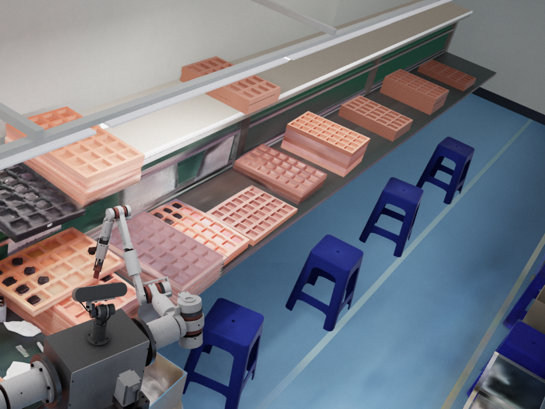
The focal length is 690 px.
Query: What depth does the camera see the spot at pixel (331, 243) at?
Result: Roughly 4.51 meters.
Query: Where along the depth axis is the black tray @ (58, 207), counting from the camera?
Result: Roughly 2.75 meters.
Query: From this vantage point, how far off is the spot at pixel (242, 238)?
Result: Roughly 3.69 meters.
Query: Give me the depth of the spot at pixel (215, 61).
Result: Roughly 4.22 meters.
